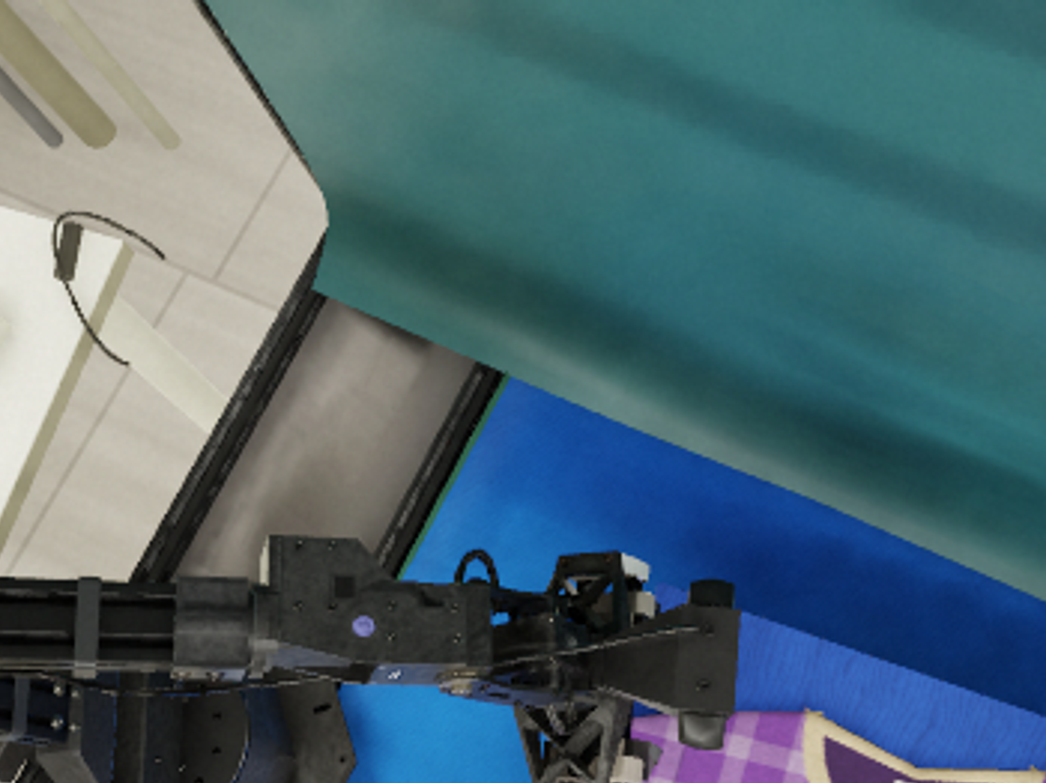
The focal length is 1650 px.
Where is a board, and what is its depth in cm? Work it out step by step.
Pixel: (778, 655)
Edge pixels: (907, 761), (936, 678)
Apparent span = √((936 - 907)² + (761 - 678)²) = 88 px
Real span ≈ 5.7 cm
Distance from the camera = focal length · real span / apparent span = 1650 · 5.7 / 88 = 106.9 cm
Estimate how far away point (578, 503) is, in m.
1.209
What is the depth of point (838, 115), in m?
0.764
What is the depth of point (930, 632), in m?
1.161
